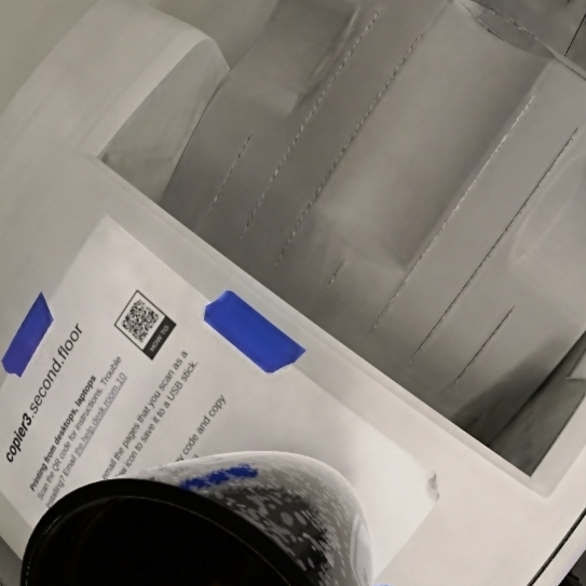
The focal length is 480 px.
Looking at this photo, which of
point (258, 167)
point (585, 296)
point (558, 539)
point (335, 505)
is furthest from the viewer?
point (258, 167)

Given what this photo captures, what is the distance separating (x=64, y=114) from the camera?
342 mm

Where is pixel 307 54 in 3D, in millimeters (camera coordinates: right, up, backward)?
(4, 191, -355)

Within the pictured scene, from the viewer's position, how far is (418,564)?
0.781 ft

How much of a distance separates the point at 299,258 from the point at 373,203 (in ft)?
0.231

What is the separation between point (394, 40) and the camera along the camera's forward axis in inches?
12.24

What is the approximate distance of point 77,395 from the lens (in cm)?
29.7

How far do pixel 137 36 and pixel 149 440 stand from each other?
30.4cm

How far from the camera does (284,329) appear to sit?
10.88 inches

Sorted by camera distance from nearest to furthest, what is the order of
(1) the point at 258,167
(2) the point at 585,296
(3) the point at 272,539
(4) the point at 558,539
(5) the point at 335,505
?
(3) the point at 272,539
(5) the point at 335,505
(4) the point at 558,539
(2) the point at 585,296
(1) the point at 258,167

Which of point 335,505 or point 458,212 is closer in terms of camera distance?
point 335,505

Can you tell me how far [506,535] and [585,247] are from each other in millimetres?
204

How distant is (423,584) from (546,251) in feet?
0.776

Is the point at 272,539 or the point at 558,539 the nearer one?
the point at 272,539

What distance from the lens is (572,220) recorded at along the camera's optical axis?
292mm

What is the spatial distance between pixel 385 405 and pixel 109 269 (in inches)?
7.75

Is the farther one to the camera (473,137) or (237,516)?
(473,137)

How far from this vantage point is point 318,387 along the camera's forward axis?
0.874ft

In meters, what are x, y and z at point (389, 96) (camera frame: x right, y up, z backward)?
(0.064, 0.142, -0.322)

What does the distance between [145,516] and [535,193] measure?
0.293 metres

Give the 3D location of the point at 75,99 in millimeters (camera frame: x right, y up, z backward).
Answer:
(-180, 154, -343)

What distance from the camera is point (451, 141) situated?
0.317 m

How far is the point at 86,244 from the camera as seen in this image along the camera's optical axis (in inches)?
12.33
